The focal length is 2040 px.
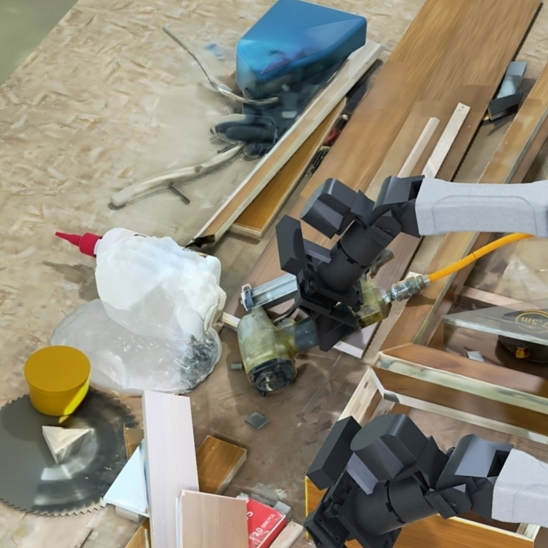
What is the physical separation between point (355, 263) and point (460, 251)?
22.7 centimetres

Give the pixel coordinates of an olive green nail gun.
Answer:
(260, 360)

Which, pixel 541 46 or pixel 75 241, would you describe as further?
pixel 541 46

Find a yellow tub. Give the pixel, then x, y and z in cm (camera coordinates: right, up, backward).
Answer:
[70,371], at (-28.2, -13.4, -281.8)

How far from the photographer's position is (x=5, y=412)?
9.290 ft

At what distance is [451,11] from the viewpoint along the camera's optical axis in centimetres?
355.5

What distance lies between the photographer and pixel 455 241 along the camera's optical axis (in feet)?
9.68

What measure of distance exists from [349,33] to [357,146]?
0.824 feet

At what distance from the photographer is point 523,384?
2717 millimetres

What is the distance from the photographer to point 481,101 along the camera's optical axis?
3.36 metres

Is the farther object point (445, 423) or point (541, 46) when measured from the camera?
point (541, 46)

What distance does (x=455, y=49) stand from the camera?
11.314 feet

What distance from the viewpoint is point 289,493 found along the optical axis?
273.5 cm

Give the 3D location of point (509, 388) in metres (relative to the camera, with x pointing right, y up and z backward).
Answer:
(0.313, -0.152, -2.712)

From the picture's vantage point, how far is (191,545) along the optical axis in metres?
2.59

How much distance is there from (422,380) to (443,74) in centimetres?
82.1

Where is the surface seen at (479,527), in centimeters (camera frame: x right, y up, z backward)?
(25.5, -31.4, -252.7)

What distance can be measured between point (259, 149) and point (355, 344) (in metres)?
0.48

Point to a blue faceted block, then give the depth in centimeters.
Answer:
(301, 34), 338.9 centimeters

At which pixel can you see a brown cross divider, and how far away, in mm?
(472, 381), 2724 mm
